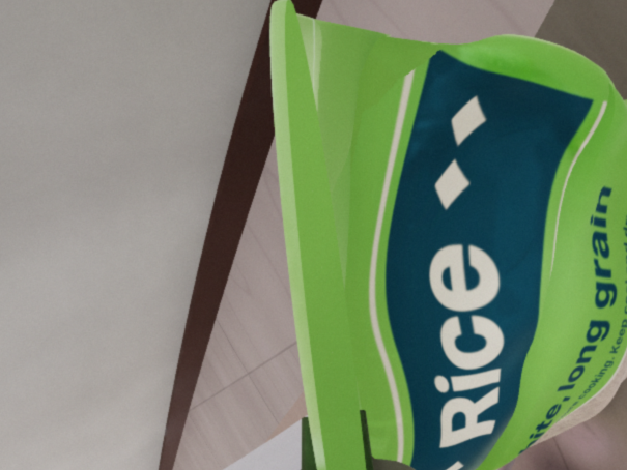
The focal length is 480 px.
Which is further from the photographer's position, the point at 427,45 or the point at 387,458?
the point at 387,458

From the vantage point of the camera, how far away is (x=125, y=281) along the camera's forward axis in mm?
798

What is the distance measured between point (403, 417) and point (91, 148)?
0.506 m

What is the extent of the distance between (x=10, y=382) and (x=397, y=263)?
879 millimetres

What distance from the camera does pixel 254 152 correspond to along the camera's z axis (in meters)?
0.767

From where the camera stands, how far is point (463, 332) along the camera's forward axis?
198 mm

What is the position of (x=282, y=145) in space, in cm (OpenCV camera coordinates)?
(-0.3, -1.0, 5.2)

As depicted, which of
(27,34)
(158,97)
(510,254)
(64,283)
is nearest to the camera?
(510,254)

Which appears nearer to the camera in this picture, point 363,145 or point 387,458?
point 363,145

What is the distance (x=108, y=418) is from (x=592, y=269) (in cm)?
129.6

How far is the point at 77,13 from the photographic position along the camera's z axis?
16.08 inches

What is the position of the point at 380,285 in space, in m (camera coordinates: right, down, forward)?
(0.027, 0.020, 0.186)

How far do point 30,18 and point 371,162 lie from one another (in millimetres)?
413

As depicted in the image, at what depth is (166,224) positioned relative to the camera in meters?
0.765

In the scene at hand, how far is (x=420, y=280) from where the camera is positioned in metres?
0.190

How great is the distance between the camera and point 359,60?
13.2cm

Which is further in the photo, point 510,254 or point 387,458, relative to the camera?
point 387,458

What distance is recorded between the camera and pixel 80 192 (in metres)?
0.586

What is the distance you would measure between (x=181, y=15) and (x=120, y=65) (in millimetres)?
92

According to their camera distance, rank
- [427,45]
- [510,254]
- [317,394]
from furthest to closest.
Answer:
[510,254]
[427,45]
[317,394]

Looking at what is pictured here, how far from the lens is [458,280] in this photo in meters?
0.191

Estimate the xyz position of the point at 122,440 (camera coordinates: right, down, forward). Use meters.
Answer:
(-0.616, 0.669, 1.365)

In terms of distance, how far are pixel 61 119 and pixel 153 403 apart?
3.442ft
